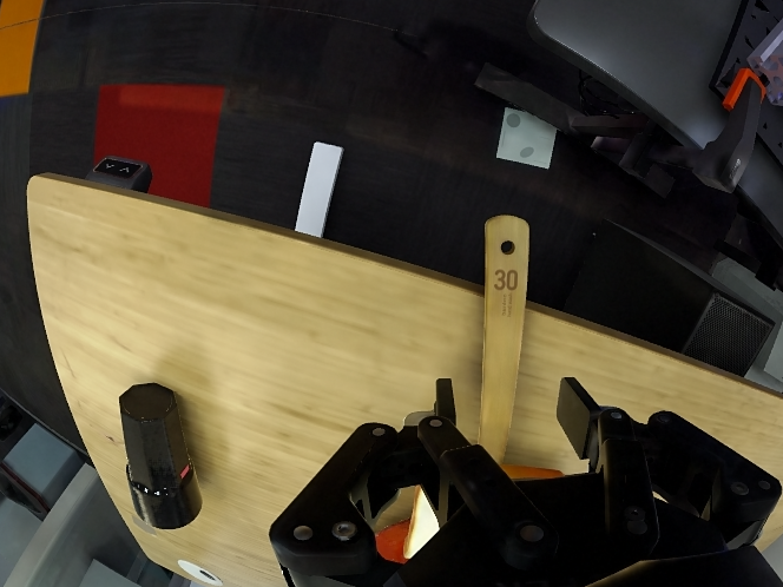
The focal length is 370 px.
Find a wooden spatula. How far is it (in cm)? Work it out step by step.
Pixel: (504, 301)
Endpoints: (483, 338), (522, 340)
Span in the image = sqrt((522 - 483)^2 + (340 - 338)^2) = 39 px
Actual span: about 2.2 cm
Depth = focal length * actual span / span in the image = 370 * 2.2 / 39 = 20.9 cm
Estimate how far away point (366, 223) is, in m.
0.99
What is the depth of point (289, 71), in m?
0.80
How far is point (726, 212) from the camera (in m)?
0.89
